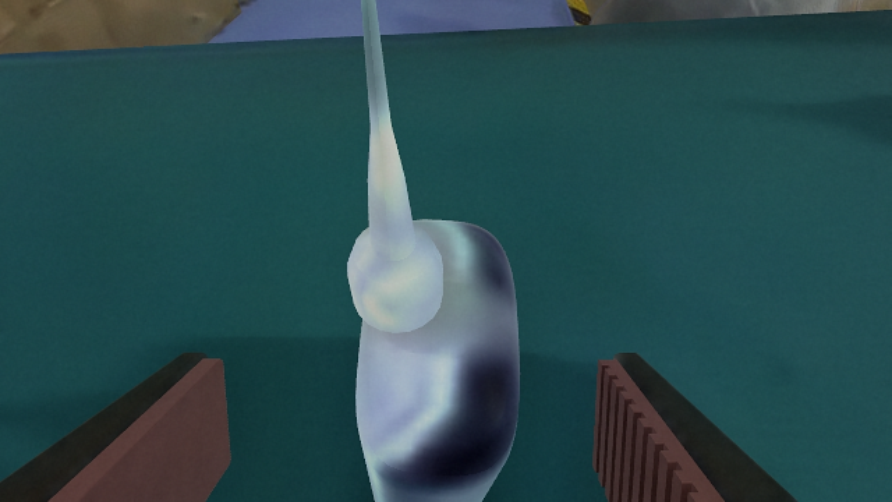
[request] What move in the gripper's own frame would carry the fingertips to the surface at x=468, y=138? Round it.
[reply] right 1 inch, then up 2 inches, then forward 5 inches
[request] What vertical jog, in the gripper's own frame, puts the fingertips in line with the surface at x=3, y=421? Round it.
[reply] down 1 inch
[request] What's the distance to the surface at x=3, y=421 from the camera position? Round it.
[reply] 6 inches
